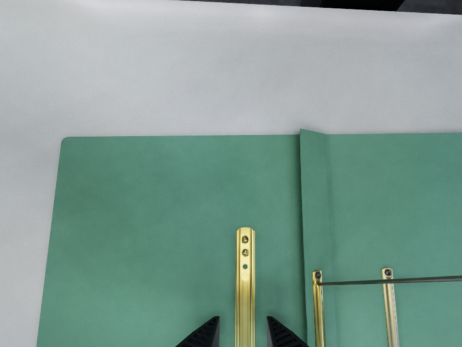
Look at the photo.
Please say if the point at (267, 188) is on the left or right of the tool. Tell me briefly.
The point at (267, 188) is positioned to the gripper's right.
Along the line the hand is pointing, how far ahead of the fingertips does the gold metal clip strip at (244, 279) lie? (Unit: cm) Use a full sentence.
In the gripper's forward direction, the gap from the tips to the gold metal clip strip at (244, 279) measures 1.4 cm.
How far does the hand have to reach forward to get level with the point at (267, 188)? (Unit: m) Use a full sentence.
To be level with the point at (267, 188), the gripper must still advance 0.015 m.
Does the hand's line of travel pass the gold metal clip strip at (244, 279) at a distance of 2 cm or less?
Nope
